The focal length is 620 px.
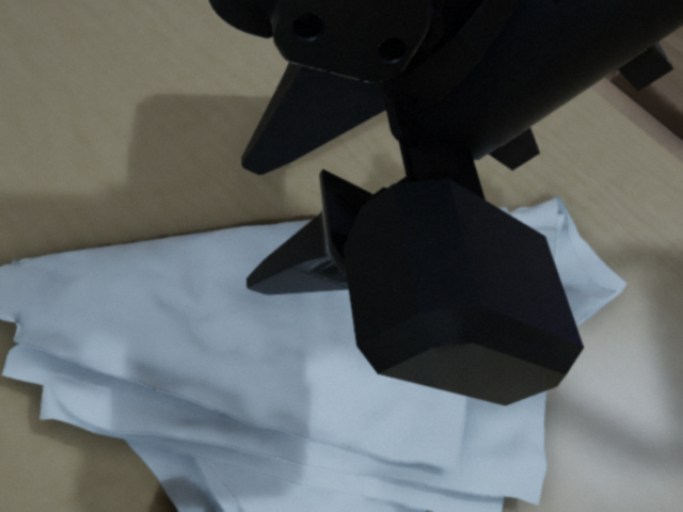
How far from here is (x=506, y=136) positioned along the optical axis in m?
0.176

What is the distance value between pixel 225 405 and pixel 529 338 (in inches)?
5.47

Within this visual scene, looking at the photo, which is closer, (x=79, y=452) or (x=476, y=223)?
(x=476, y=223)

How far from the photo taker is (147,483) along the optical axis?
9.63 inches

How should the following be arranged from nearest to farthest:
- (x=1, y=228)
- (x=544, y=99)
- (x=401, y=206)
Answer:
(x=401, y=206), (x=544, y=99), (x=1, y=228)

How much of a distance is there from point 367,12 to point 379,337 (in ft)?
0.214

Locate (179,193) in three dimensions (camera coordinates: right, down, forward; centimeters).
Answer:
(-7.8, -3.0, 29.9)

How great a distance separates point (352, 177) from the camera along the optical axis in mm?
314

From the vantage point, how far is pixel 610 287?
11.70 inches

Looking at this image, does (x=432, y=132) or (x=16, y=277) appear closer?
(x=432, y=132)

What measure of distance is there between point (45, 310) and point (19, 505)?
74 millimetres

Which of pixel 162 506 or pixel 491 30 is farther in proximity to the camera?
pixel 162 506

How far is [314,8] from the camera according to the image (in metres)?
0.115

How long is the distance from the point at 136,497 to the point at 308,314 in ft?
0.321

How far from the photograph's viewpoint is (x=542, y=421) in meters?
0.260

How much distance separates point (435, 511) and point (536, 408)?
60mm

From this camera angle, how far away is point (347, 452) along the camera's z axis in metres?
0.248

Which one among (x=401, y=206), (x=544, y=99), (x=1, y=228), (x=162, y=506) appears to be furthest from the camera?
(x=1, y=228)

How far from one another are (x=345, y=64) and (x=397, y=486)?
0.591 ft

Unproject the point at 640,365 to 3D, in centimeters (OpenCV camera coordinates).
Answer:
(13.8, 5.1, 28.8)

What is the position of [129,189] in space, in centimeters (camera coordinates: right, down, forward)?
(-10.1, -3.2, 29.7)

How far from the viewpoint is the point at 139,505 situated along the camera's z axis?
9.50 inches

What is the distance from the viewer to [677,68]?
143.1cm
